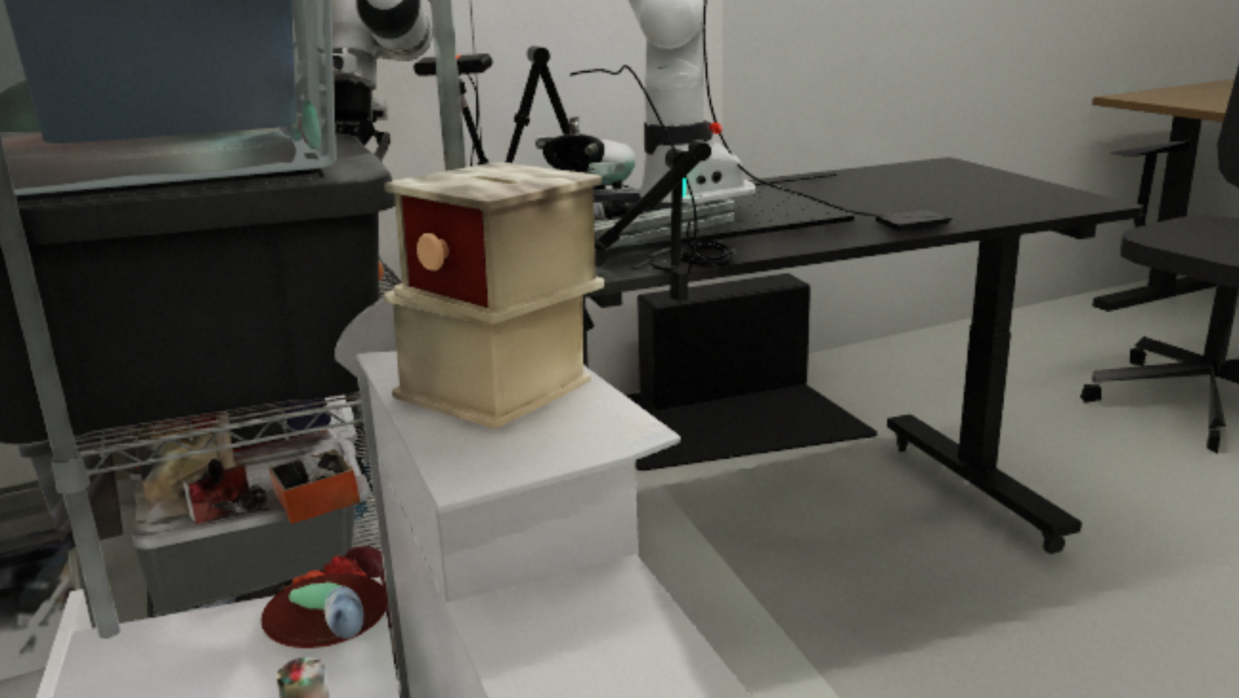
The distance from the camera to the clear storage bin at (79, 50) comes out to 117 centimetres.
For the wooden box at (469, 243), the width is 21 centimetres.
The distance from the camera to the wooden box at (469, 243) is 103 centimetres.
